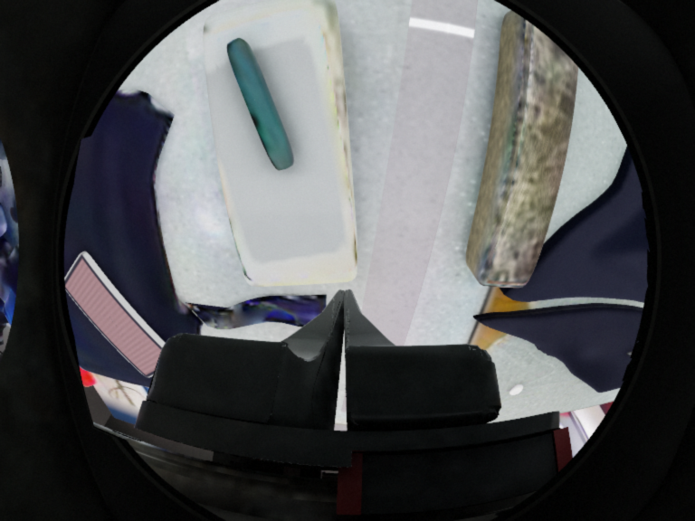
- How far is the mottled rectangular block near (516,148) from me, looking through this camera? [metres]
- Around 0.169m.
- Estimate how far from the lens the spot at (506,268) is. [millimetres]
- Around 209mm.
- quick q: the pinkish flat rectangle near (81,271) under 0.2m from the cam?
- No.
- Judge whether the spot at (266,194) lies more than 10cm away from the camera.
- Yes.
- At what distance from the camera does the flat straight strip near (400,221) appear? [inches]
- Around 9.4in.
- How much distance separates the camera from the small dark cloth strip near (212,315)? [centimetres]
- Around 28.5cm.
